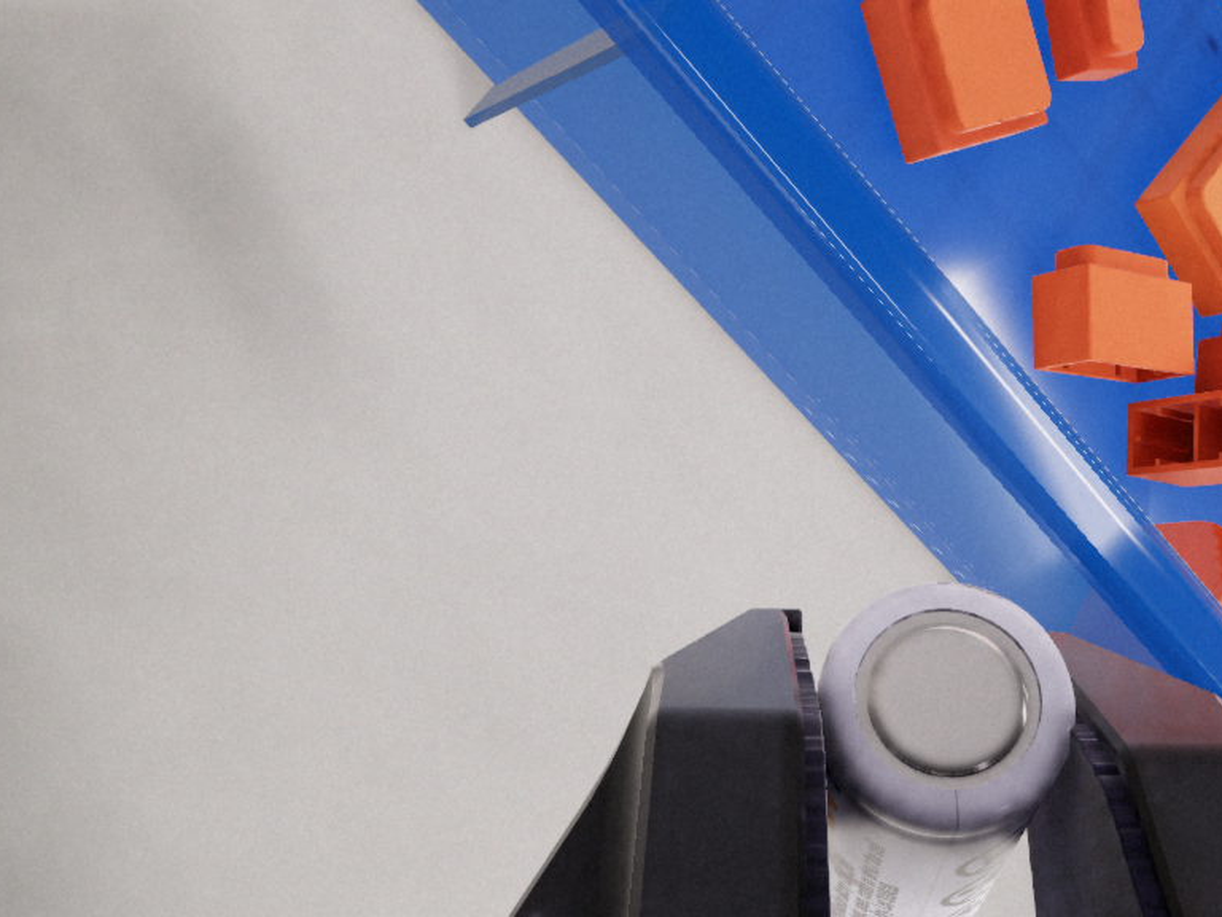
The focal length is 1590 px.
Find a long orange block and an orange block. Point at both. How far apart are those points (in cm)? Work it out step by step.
Long orange block: at (1213, 239), depth ≈ 33.9 cm
Orange block: at (1128, 293), depth ≈ 31.6 cm
Difference in the image plane ≈ 2.7 cm
Depth difference = 33.9 - 31.6 = 2.3 cm
Total distance = sqrt(difference in the image plane^2 + depth difference^2) = sqrt(2.7^2 + 2.3^2) = 3.5 cm
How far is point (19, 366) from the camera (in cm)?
21.0
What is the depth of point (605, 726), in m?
0.259
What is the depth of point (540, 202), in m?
0.259
